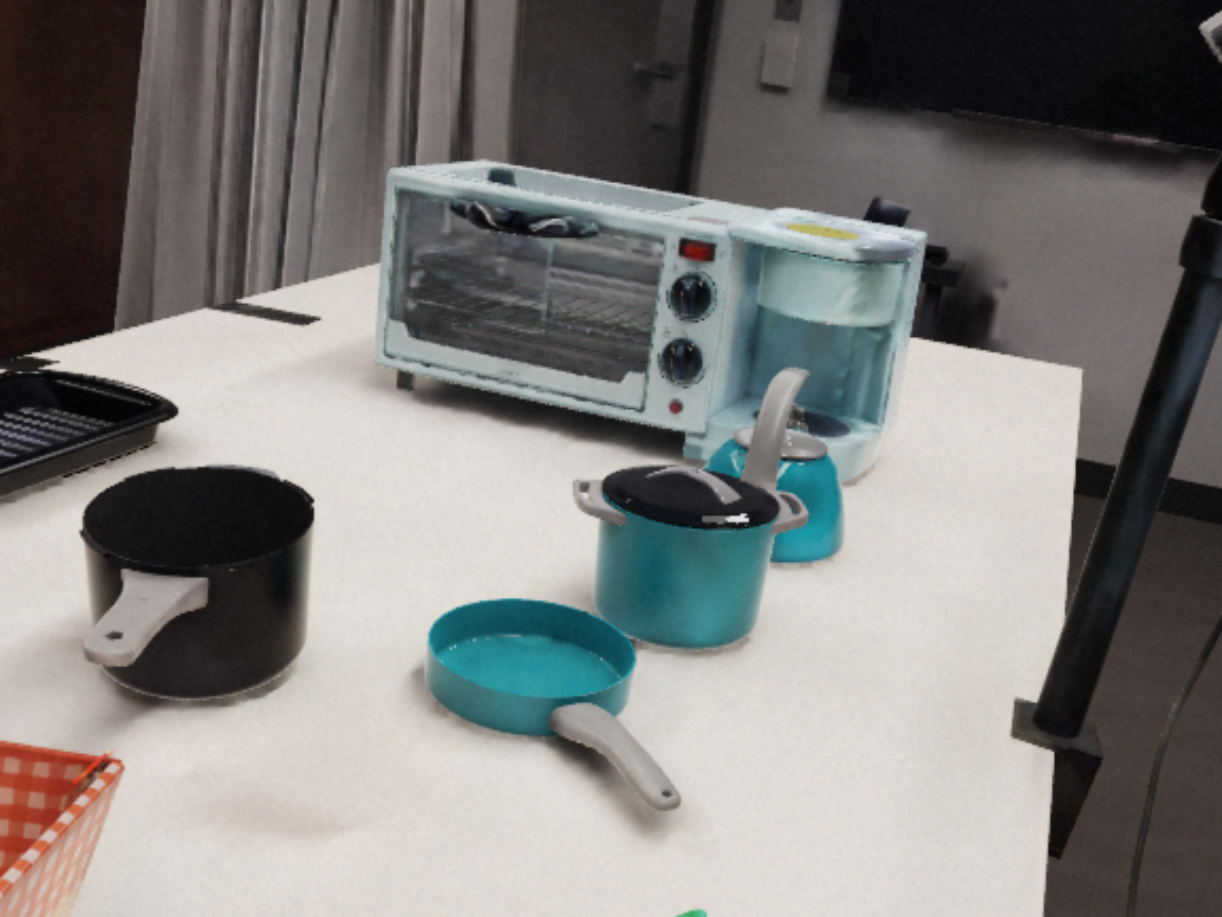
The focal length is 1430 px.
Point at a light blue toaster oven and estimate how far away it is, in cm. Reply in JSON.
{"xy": [527, 249], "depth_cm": 121.6}
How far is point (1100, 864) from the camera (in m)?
2.141
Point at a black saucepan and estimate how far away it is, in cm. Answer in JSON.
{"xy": [211, 544], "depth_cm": 80.1}
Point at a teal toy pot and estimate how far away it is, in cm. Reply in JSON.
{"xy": [648, 557], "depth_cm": 84.2}
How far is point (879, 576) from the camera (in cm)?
103.3
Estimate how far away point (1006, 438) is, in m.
1.463
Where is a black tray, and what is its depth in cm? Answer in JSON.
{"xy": [13, 427], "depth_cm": 107.1}
